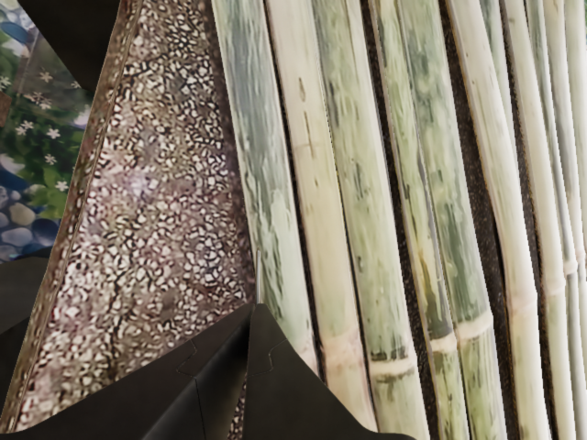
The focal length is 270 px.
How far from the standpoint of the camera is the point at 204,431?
0.208ft

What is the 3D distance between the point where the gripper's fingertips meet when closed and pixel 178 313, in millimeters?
61

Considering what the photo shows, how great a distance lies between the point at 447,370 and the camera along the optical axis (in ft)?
0.619

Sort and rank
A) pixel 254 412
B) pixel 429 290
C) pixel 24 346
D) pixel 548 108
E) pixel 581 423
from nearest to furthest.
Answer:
pixel 254 412 < pixel 24 346 < pixel 429 290 < pixel 548 108 < pixel 581 423

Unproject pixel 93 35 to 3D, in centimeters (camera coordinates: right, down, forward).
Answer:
(-30.1, -27.8, 41.1)

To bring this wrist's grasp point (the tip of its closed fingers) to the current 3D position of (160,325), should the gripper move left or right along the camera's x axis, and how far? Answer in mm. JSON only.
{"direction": "left", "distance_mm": 55}

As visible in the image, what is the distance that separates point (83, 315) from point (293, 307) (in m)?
0.102

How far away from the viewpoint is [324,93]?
15.6 cm

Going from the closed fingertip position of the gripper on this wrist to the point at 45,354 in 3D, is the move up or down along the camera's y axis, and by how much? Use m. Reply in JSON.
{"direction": "down", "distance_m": 0.024}

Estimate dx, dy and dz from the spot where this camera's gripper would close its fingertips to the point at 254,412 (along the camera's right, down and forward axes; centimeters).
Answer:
(0.8, -0.5, -6.6)

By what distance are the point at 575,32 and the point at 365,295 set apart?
13.65 inches

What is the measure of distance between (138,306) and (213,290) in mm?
37

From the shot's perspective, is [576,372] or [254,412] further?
[576,372]

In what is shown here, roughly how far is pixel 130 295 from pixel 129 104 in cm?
9.8

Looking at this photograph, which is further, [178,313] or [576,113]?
[576,113]

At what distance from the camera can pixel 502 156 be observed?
0.203 meters

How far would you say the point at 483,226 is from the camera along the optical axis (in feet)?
0.853

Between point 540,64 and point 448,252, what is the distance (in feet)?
0.656

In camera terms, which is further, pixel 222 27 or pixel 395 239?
pixel 395 239

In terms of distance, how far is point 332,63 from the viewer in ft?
0.508

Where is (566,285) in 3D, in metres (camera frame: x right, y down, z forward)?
(0.249, 0.060, 0.249)

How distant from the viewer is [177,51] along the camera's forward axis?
15.0 centimetres

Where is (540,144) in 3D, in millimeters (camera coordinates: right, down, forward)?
(211, -65, 233)

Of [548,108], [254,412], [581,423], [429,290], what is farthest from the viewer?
[581,423]

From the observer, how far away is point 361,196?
0.162 meters

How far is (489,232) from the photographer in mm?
263

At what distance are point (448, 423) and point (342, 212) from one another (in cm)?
16.9
